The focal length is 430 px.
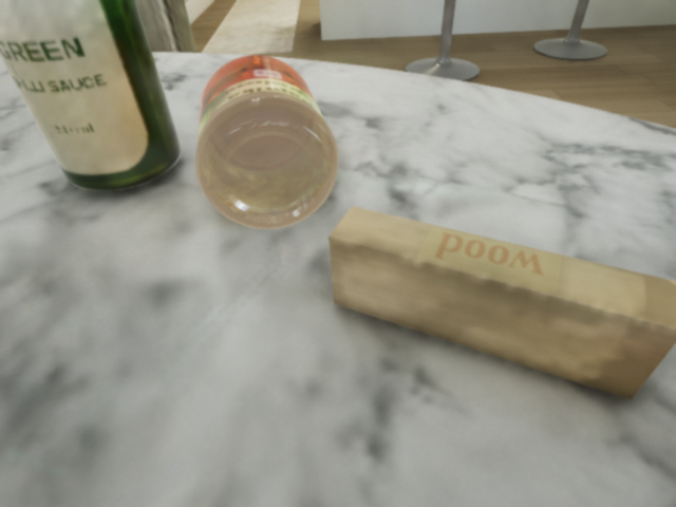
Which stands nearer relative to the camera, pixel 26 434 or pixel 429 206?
pixel 26 434

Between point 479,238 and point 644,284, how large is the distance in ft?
0.114

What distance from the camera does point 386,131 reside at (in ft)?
0.672

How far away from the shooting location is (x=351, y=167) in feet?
0.595

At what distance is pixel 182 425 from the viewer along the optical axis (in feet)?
0.322

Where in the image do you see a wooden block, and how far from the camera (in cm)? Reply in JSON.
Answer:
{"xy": [584, 306], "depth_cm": 8.7}

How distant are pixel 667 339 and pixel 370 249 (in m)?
0.062

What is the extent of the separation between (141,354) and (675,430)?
128 mm

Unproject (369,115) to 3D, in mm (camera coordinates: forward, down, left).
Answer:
(219, -71, -16)

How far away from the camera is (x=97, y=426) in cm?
9.9

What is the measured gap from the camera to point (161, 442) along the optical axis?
0.095 meters

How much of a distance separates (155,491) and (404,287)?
0.070 meters

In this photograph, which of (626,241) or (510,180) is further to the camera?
(510,180)

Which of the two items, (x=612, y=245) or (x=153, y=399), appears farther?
(x=612, y=245)

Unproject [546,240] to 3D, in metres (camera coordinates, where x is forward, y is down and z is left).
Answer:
(0.141, -0.004, -0.069)

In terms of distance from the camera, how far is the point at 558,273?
0.306 ft

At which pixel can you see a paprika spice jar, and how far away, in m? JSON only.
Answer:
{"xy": [246, 136], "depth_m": 0.123}

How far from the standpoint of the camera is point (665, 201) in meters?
0.154

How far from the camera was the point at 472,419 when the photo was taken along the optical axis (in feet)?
0.315
